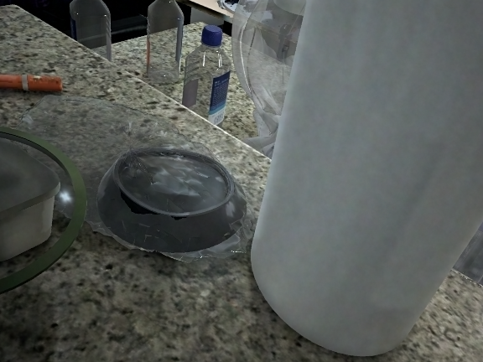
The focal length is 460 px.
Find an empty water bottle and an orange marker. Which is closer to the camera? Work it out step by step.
Empty water bottle: at (162, 25), depth: about 81.8 cm
Orange marker: at (18, 80), depth: about 56.8 cm
Depths: 56.8 < 81.8
Answer: orange marker
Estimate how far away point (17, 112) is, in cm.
54.6
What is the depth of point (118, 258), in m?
0.413
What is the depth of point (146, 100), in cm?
62.2
